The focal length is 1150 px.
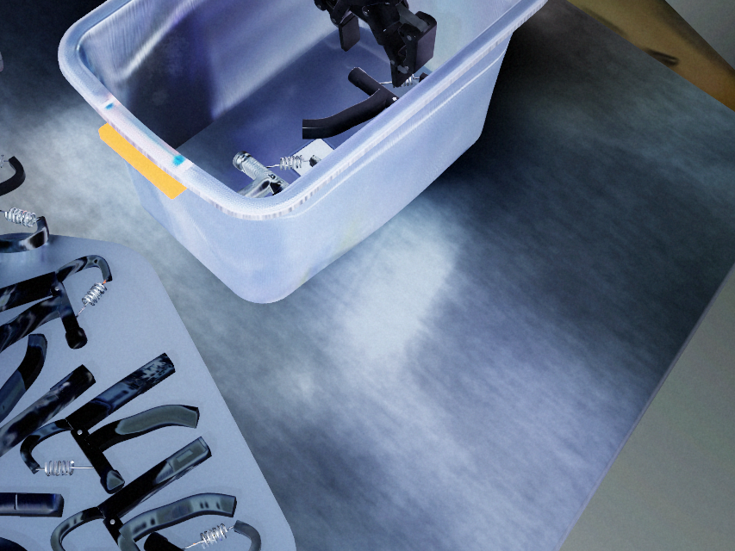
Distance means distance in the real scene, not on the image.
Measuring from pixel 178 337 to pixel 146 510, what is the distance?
0.534 feet

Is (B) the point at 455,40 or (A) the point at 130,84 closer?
(A) the point at 130,84

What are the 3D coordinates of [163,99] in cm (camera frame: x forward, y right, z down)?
(111.5, -19.8, -17.1)

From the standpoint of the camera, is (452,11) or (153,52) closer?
(153,52)

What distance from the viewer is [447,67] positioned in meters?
0.97

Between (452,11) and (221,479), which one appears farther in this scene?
(452,11)

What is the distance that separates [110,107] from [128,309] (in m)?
0.21

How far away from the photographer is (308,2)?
1193 millimetres

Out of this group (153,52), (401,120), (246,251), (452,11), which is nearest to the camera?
(401,120)

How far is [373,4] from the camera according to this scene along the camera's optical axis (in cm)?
101.1

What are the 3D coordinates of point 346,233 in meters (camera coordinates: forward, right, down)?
(1.073, -0.019, -0.039)

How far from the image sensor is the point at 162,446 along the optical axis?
3.285 ft

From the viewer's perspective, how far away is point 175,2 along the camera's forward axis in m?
1.04

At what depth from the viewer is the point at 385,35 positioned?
1.03m

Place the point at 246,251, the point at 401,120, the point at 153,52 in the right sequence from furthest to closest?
the point at 153,52 > the point at 246,251 > the point at 401,120

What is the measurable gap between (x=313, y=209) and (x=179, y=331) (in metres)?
0.18

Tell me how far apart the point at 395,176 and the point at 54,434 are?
1.242 feet

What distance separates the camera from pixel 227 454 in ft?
3.28

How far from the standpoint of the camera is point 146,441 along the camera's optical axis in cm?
100.3

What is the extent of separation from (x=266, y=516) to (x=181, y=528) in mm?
72

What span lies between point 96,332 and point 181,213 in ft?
0.45

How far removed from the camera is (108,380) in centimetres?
103.1

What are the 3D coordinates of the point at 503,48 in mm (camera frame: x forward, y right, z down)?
(1050, 124, -207)
